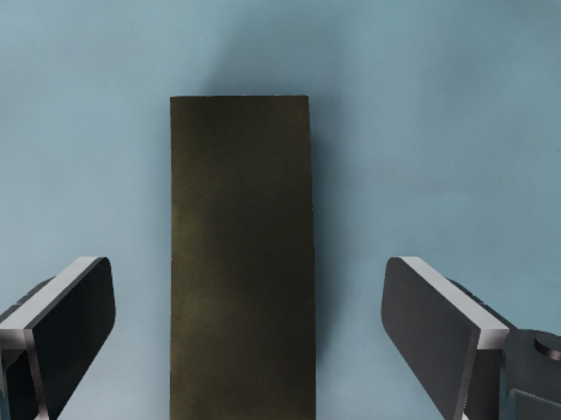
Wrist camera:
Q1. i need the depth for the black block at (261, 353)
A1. 115 mm

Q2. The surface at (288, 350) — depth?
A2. 116 mm

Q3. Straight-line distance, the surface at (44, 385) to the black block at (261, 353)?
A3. 67 mm

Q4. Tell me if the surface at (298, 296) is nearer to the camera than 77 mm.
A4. nope

